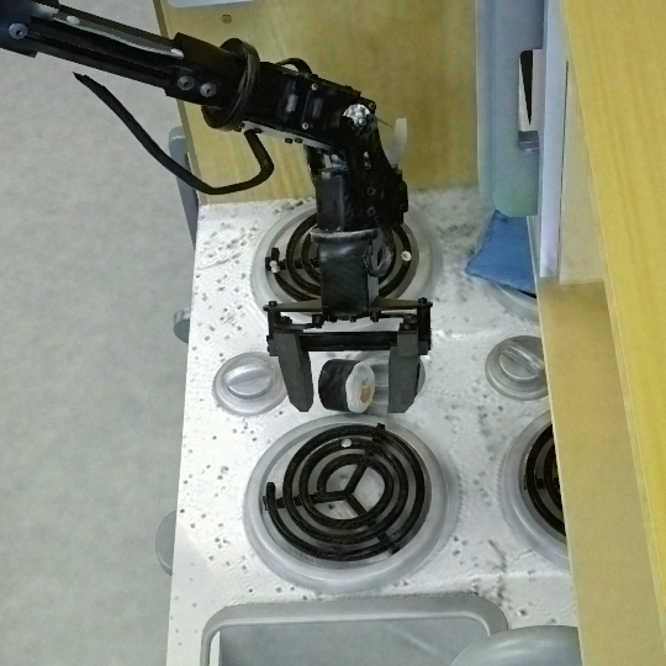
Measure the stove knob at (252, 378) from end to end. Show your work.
Actual span ≈ 3.6 cm
Edge pixels: (223, 378), (275, 378)
Span in the image = 275 - 223 = 52 px
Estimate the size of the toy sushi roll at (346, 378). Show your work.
Actual span ≈ 3.5 cm
Edge pixels: (343, 411), (349, 360)
Span in the image = sqrt((349 - 343)^2 + (411 - 360)^2) = 51 px
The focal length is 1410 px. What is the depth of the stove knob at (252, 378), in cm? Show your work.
Distance from the camera = focal length * actual span / span in the image = 1410 * 3.6 / 52 = 97.6 cm
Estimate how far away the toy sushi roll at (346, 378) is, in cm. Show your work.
Distance from the camera = focal length * actual span / span in the image = 1410 * 3.5 / 51 = 96.8 cm
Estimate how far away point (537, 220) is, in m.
0.703
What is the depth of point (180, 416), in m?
1.749
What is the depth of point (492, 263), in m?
1.005
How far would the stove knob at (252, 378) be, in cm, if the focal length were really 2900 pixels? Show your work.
Distance from the camera = focal length * actual span / span in the image = 2900 * 3.6 / 52 = 200.8 cm
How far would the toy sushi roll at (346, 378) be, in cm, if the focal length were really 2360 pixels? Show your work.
Distance from the camera = focal length * actual span / span in the image = 2360 * 3.5 / 51 = 162.0 cm
